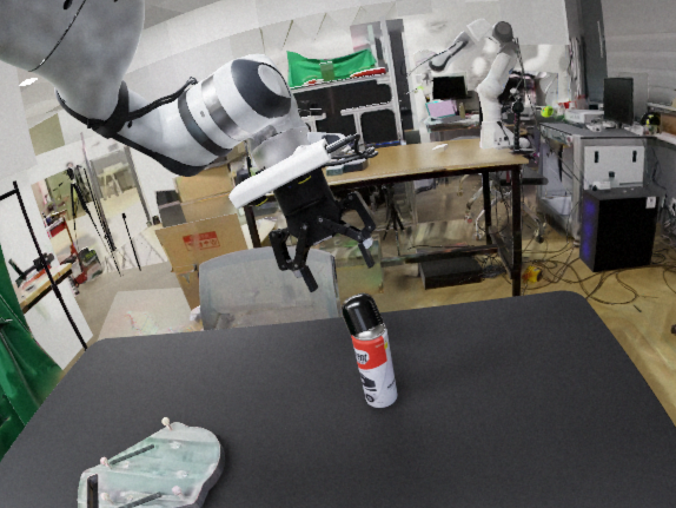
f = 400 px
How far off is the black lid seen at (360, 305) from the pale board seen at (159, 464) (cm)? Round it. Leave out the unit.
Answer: 42
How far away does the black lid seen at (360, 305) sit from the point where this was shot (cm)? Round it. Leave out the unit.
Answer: 55
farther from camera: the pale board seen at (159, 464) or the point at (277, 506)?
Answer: pale board seen at (159, 464)
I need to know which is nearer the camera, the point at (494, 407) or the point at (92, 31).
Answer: point at (92, 31)
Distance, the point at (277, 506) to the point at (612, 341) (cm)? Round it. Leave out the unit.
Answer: 64
